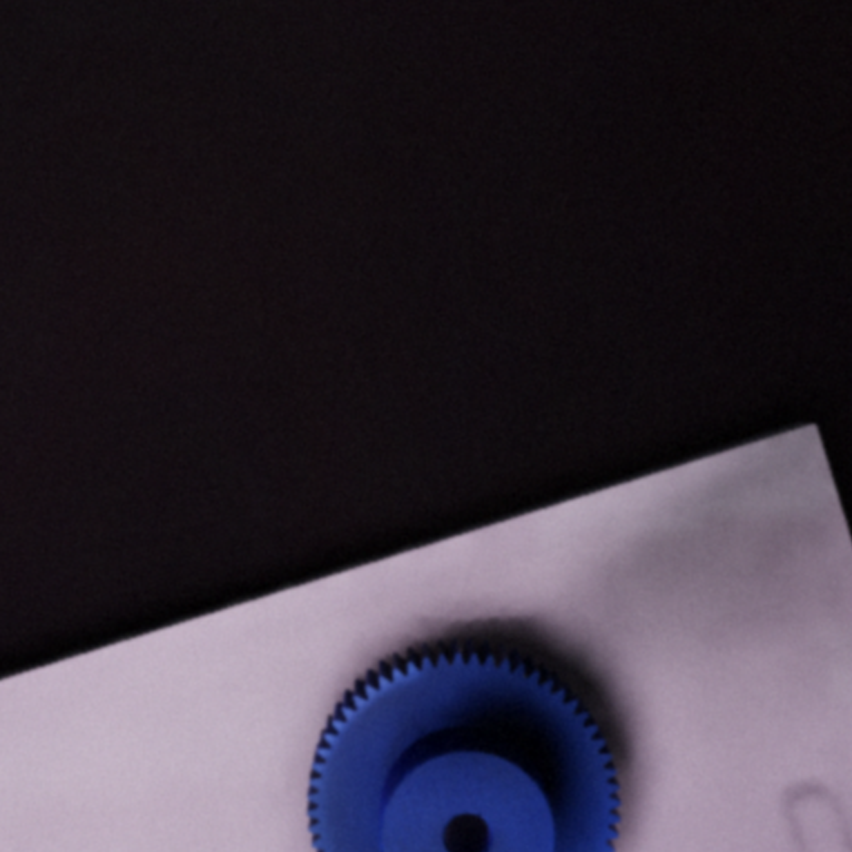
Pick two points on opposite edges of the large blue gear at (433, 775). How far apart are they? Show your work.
Actual span ≈ 6.0 cm
Endpoints: (310, 775), (615, 775)
Apparent span = 615 − 310 = 305 px
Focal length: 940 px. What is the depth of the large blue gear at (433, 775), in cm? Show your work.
Depth = focal length × actual span / apparent span = 940 × 6.0 / 305 = 18.5 cm
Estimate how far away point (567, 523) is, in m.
0.20
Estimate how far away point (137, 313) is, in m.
0.20
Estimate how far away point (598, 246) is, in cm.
19.9
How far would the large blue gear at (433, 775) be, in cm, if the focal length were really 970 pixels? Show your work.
Depth = focal length × actual span / apparent span = 970 × 6.0 / 305 = 19.1 cm
